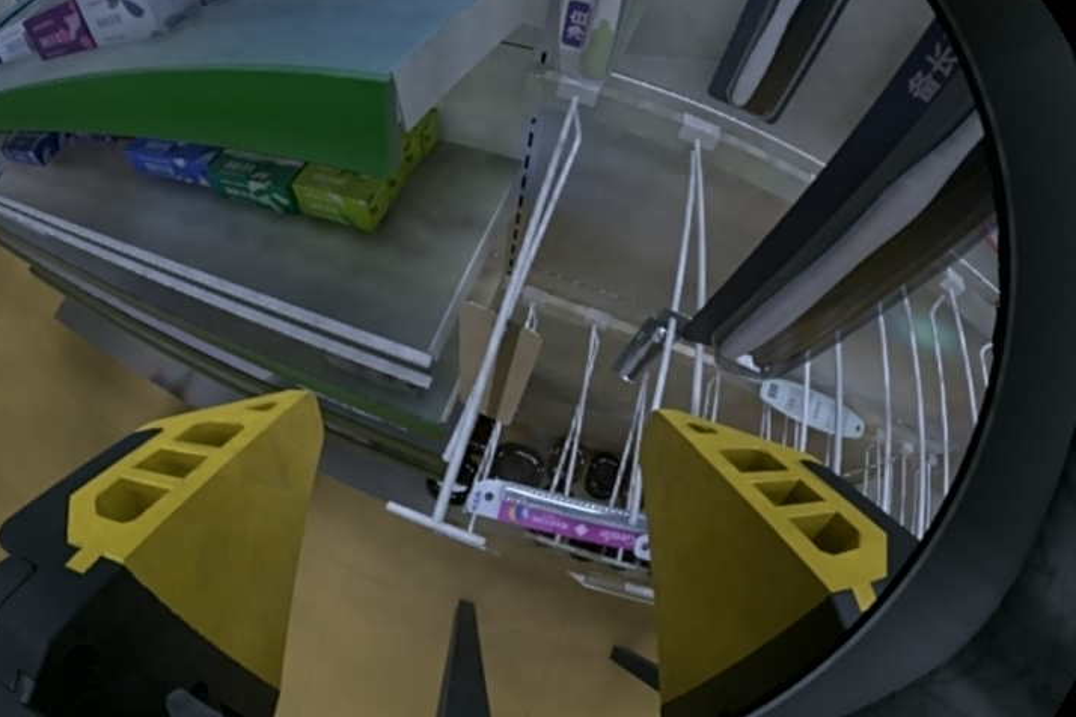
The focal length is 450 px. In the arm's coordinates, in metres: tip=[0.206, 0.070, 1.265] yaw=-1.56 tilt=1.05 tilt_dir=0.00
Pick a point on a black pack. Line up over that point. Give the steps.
Black pack: pixel (900, 220)
Going straight down, the gripper lands at: (468, 535)
Offset right in the image ≈ 0.092 m
Offset up in the image ≈ 0.035 m
Image right, in the arm's axes = (cos(yaw), sin(yaw)) = (cos(-1.56), sin(-1.56)) = (0.011, -1.000)
Image up, in the arm's axes = (-sin(yaw), cos(yaw)) = (1.000, 0.011)
Move = offset right × image right + offset up × image up = 0.092 × (0.011, -1.000) + 0.035 × (1.000, 0.011) = (0.036, -0.092) m
Target = tip + move = (0.206, 0.070) + (0.036, -0.092) = (0.242, -0.022) m
Distance to move = √(0.036² + (-0.092)²) = 0.099 m
Lined up to begin with (within 0.02 m)? 0.099 ≥ 0.02, so no
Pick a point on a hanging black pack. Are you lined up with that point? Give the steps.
Hanging black pack: pixel (754, 79)
Going straight down, the gripper lands at: (468, 535)
Offset right in the image ≈ 0.159 m
Offset up in the image ≈ 0.230 m
Image right, in the arm's axes = (cos(yaw), sin(yaw)) = (cos(-1.56), sin(-1.56)) = (0.011, -1.000)
Image up, in the arm's axes = (-sin(yaw), cos(yaw)) = (1.000, 0.011)
Move = offset right × image right + offset up × image up = 0.159 × (0.011, -1.000) + 0.230 × (1.000, 0.011) = (0.232, -0.156) m
Target = tip + move = (0.206, 0.070) + (0.232, -0.156) = (0.438, -0.086) m
Distance to move = √(0.232² + (-0.156)²) = 0.280 m
Lined up (within 0.02 m)? 0.280 ≥ 0.02, so no
